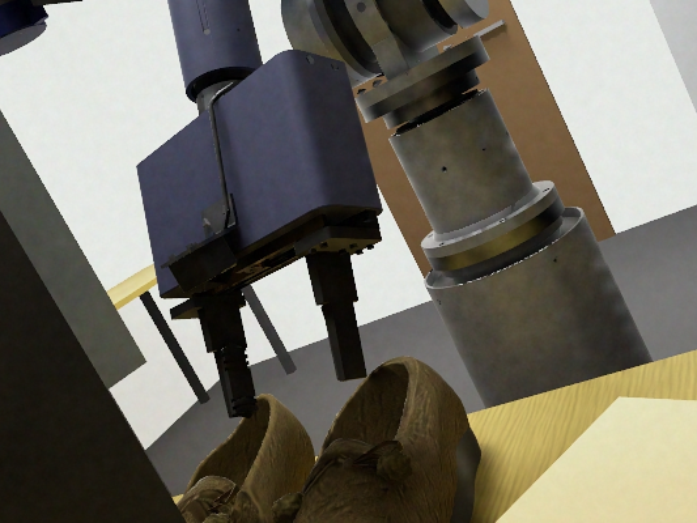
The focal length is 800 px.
**Pick the nearer of the point at 484,318 and the point at 232,64.**
The point at 232,64, I think.

**Range to the point at 559,490? Roughly is fine.**
It's 25 cm away.

**The point at 317,200 — depth? Roughly is fine.**
Looks like 37 cm.

**Estimate how far from the lens the point at 296,115 is. Roughly is fine.**
The camera is 38 cm from the point at 296,115.

